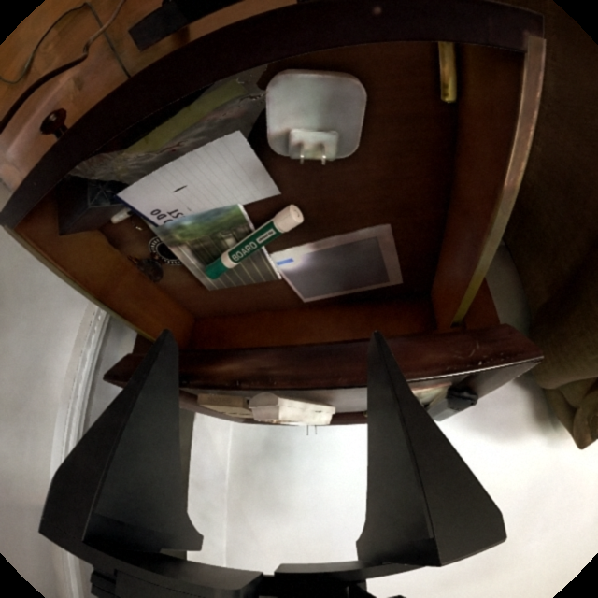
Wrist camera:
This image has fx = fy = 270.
### How far off is the white box near <282, 408> from whoever took this picture? Use a full sentence.
The white box near <282, 408> is at a depth of 0.339 meters.

### Say the depth of point <268, 264>. Tell me briefly.
From the lens, point <268, 264> is about 0.282 meters away.

### Do you think the green grey sheet near <210, 229> or the grey paper near <371, 263> is closer to the camera? Use a full sentence.
Measured from the camera, the closer of the green grey sheet near <210, 229> and the grey paper near <371, 263> is the green grey sheet.

### Depth to the small yellowish cylinder near <446, 71>, please. Use a full sentence.
The z-distance from the camera to the small yellowish cylinder near <446, 71> is 0.102 meters.

### Is the distance from the camera to the green white marker near <265, 233> smaller than the distance from the camera to the white charger near <303, 102>?
Nope

### What's the distance to point <156, 315> from the camera position? Tell me briefly.
Point <156, 315> has a depth from the camera of 0.329 meters.

